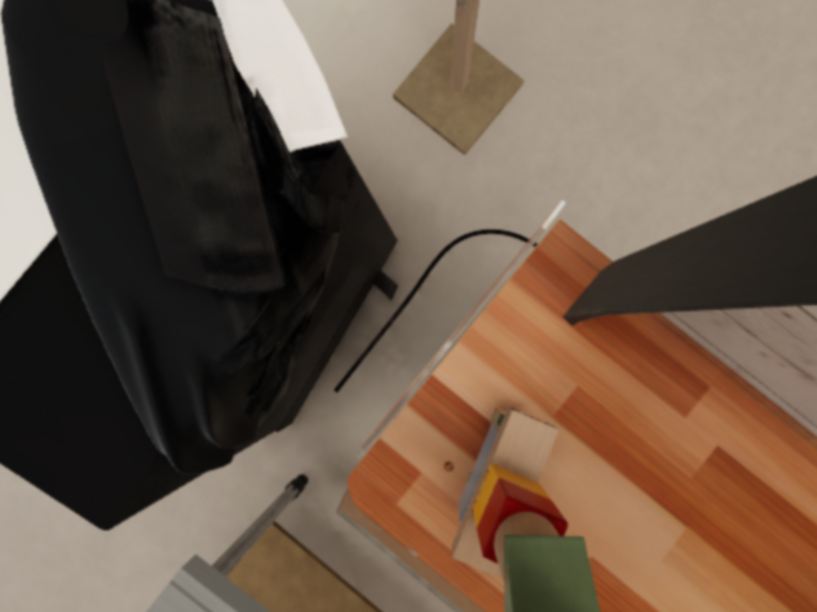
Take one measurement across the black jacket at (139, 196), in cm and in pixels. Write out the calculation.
Actual size ≈ 19.7 cm
Edge pixels: (58, 235), (280, 131)
Size in pixels = sqrt((280 - 58)^2 + (235 - 131)^2) = 245 px
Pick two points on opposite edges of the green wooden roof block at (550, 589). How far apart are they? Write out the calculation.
Actual size ≈ 3.0 cm
Edge pixels: (504, 589), (594, 589)
Size in pixels = 594 - 504 = 90 px
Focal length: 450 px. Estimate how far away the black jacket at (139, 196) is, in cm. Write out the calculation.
Distance from the camera = focal length * actual size / size in pixels = 450 * 19.7 / 245 = 36.2 cm
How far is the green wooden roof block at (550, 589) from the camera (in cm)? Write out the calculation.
Distance from the camera = focal length * actual size / size in pixels = 450 * 3.0 / 90 = 15.0 cm
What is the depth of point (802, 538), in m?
0.326
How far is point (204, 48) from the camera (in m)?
0.360
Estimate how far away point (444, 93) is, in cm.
86.7
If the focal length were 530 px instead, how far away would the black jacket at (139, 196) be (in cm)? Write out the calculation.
Distance from the camera = focal length * actual size / size in pixels = 530 * 19.7 / 245 = 42.6 cm
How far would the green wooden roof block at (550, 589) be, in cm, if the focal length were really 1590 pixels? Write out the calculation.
Distance from the camera = focal length * actual size / size in pixels = 1590 * 3.0 / 90 = 53.0 cm
